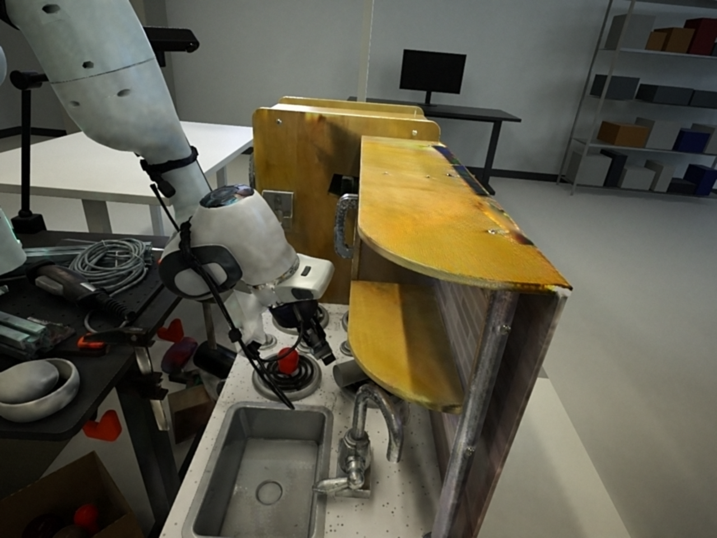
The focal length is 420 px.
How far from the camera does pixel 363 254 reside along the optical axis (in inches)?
25.91

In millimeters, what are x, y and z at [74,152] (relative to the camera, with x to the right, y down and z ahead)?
(-1047, -430, 1539)

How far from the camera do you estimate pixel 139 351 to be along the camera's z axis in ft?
2.10

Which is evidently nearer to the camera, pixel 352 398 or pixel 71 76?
pixel 71 76

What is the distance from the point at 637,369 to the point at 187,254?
2.00 metres

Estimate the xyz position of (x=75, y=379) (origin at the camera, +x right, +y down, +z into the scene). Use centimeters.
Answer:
(-37.3, 14.6, 55.1)

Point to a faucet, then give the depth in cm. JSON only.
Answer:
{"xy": [392, 428], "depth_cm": 50.8}

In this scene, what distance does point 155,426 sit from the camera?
2.940 feet

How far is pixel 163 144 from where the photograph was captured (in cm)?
52.2

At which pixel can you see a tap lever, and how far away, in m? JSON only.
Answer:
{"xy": [335, 485], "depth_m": 0.581}

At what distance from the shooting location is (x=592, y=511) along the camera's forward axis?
122.1 cm

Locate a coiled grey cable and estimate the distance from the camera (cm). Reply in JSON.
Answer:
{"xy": [96, 246], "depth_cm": 82.3}

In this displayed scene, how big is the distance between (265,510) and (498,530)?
0.81m

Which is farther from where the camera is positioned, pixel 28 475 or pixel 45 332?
pixel 28 475

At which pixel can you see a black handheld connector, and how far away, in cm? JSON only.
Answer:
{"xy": [72, 291], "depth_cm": 70.3}

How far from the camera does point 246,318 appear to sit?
0.61m

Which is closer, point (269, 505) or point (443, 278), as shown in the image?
point (443, 278)

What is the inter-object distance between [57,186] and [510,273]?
51.97 inches

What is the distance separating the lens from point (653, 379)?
1.78 metres

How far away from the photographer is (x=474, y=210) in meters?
0.49

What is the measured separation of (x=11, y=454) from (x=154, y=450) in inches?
27.33
